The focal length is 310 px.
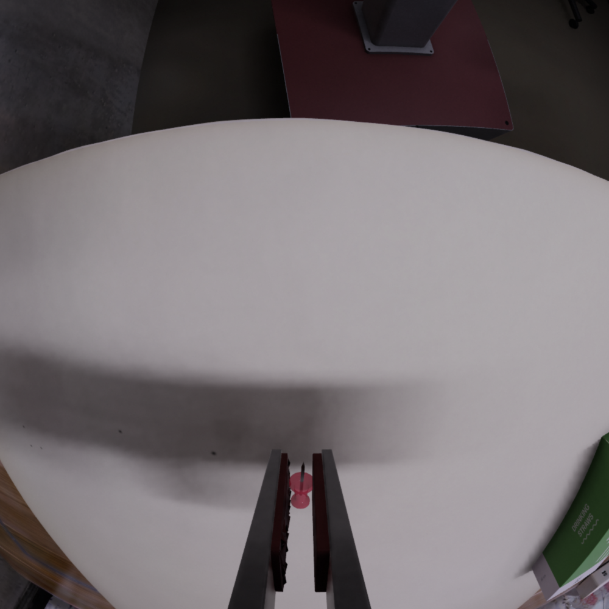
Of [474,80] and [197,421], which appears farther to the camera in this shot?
[474,80]

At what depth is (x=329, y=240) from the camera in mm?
109

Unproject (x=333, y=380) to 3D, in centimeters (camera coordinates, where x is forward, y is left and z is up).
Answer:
(12.2, -1.2, -3.1)

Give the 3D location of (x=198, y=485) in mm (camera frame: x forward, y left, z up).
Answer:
(138, 56, -96)

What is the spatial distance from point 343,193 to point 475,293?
6.7cm

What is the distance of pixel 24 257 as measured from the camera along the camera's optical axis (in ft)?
0.356

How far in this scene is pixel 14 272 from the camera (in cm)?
11.0

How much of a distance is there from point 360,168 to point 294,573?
0.819 ft

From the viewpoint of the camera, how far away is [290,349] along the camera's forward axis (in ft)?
0.389

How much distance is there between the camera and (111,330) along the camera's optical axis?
117 mm

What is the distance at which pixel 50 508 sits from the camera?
155 millimetres

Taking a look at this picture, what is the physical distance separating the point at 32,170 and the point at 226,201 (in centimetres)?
10.8

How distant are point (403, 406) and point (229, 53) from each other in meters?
1.188

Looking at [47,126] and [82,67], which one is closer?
[47,126]

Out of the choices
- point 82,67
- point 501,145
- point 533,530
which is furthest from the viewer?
point 82,67

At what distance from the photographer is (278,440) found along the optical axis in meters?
0.129

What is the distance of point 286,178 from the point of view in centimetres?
10.3
